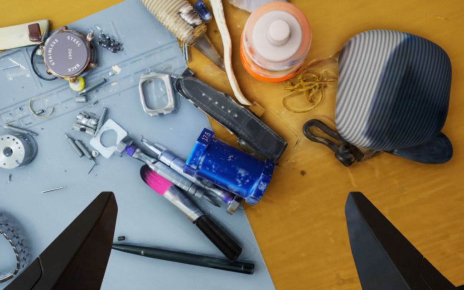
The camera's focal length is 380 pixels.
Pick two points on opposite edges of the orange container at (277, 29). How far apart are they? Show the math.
True size ≈ 5.0 cm
Edges: (243, 30), (307, 53)
Size in the image = √((307 - 243)² + (53 - 30)²) = 68 px
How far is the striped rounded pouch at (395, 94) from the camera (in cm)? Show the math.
True size ≈ 10.5 cm
Edges: (392, 154), (399, 31)
Size in the image = √((399 - 392)² + (154 - 31)²) = 123 px
Distance = focal length · true size / size in the image = 380 · 10.5 / 123 = 32.4 cm
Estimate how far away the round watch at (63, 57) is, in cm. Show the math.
True size ≈ 5.3 cm
Edges: (46, 70), (93, 36)
Size in the image = √((93 - 46)² + (70 - 36)²) = 58 px
Distance = focal length · true size / size in the image = 380 · 5.3 / 58 = 34.7 cm
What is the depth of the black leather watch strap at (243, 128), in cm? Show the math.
True size ≈ 11.7 cm
Edges: (180, 75), (279, 158)
Size in the image = √((279 - 180)² + (158 - 75)²) = 129 px
Distance = focal length · true size / size in the image = 380 · 11.7 / 129 = 34.5 cm
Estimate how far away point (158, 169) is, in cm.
34.9
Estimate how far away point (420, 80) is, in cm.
30.6
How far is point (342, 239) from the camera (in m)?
0.36
